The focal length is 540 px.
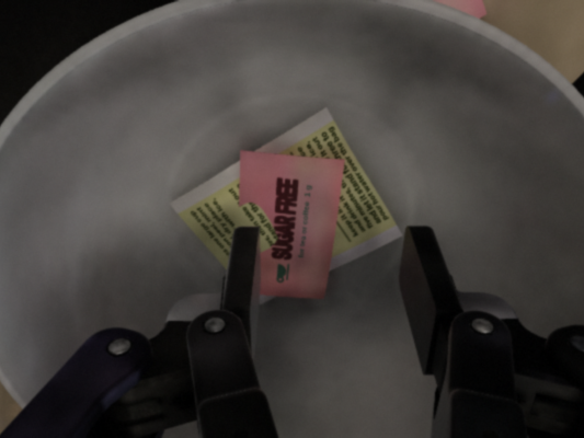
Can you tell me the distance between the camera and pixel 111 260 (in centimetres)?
18.5

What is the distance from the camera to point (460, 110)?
0.159 m

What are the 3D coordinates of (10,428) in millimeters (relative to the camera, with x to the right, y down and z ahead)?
(-47, 35, 90)

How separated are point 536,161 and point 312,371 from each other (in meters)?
0.117

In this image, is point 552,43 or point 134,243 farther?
point 134,243

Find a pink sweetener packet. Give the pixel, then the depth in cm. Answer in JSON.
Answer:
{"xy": [305, 226], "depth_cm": 18.8}

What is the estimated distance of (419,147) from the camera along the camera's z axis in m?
0.177

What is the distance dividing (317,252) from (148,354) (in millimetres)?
97

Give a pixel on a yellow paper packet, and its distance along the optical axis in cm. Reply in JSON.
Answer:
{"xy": [366, 209], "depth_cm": 18.7}

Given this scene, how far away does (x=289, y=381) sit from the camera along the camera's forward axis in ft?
0.700

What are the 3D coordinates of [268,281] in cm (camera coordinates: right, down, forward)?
(-0.9, 2.4, 20.3)

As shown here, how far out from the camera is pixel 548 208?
157 millimetres

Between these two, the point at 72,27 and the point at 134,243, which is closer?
the point at 72,27

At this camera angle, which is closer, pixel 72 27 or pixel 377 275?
pixel 72 27

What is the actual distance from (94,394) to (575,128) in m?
0.114

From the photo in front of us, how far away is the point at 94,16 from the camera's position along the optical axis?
16.2 cm

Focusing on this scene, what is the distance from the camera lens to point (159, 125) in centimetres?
16.7

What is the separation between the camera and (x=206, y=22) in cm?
12.9
